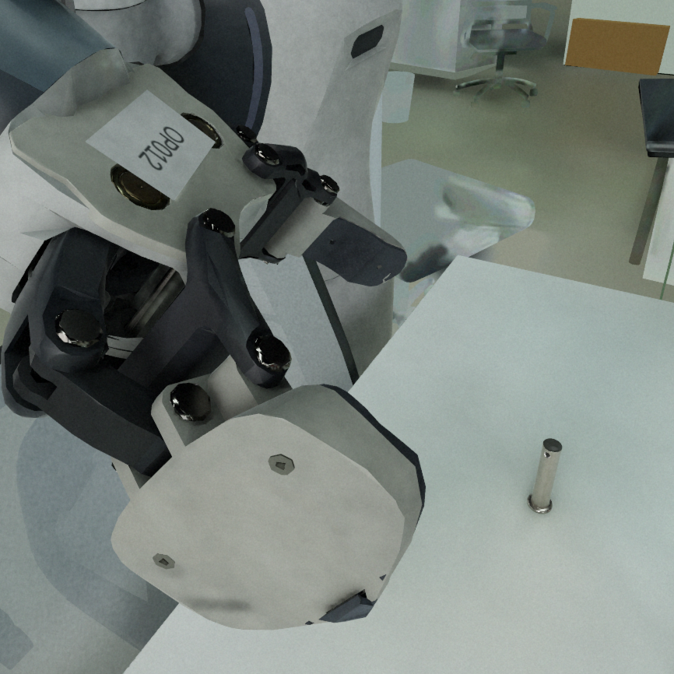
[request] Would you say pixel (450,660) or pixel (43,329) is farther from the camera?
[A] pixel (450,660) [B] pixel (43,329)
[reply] [A]
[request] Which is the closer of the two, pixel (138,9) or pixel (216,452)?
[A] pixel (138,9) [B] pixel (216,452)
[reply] [B]
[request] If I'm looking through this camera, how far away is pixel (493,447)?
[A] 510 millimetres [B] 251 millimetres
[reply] [A]
